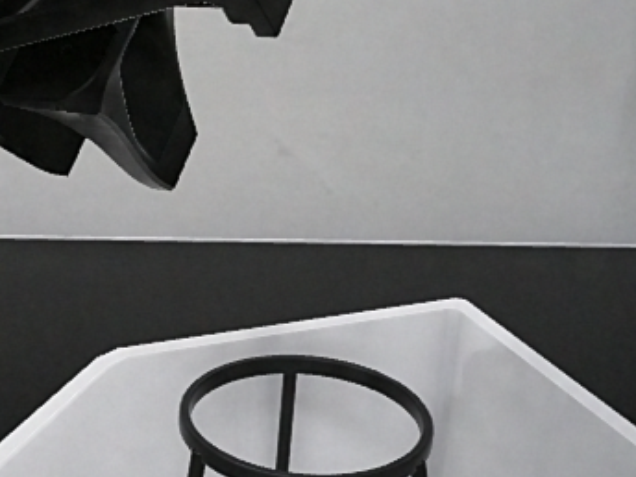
closest to lens, the spot at pixel 296,233 or the black tripod stand at 224,464: black tripod stand at 224,464
line length the black tripod stand at 224,464 to the spot at pixel 296,233 (millimetres): 512
farther from viewpoint the spot at pixel 527,307 vs the spot at pixel 152,126: spot at pixel 527,307
further back: the spot at pixel 152,368 or the spot at pixel 318,104: spot at pixel 318,104
nearest to cam (the spot at pixel 553,78|the spot at pixel 163,409): spot at pixel 163,409
